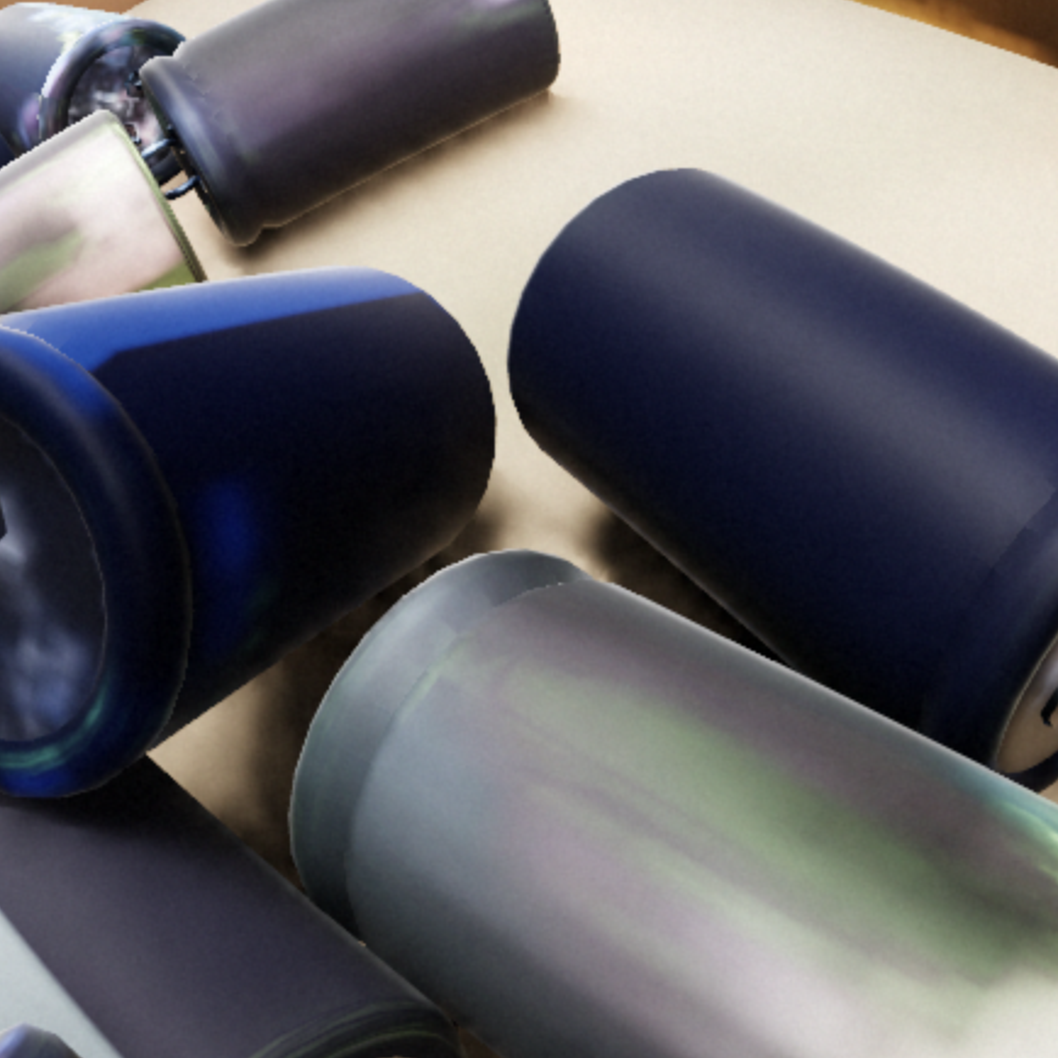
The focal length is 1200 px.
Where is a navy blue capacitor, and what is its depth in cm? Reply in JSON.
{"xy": [1027, 613], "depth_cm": 7.6}
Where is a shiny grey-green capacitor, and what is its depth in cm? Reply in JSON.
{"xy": [705, 988], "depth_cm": 6.5}
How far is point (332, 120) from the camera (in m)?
0.17
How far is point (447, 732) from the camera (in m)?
0.08
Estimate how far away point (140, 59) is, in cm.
19.2
